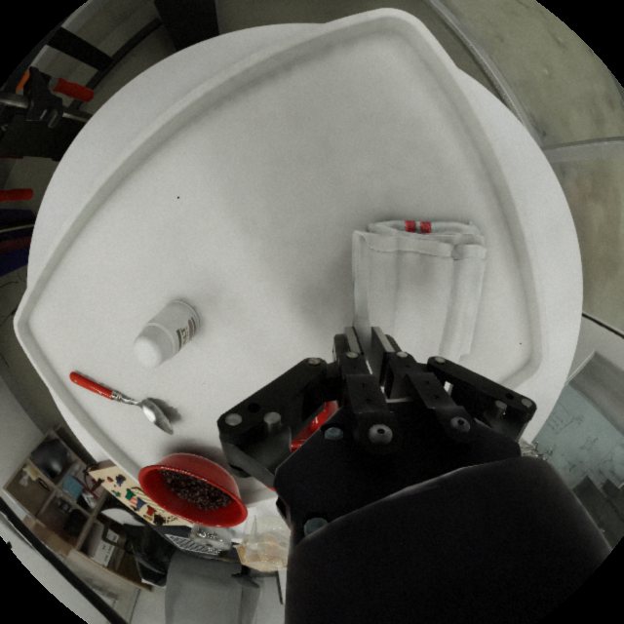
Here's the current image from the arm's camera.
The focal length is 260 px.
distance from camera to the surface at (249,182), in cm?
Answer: about 20.1 cm
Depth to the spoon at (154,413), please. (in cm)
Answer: about 28.2 cm
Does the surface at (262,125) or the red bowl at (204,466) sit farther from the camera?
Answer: the red bowl at (204,466)
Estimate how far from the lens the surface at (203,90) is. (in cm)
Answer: about 14.8 cm
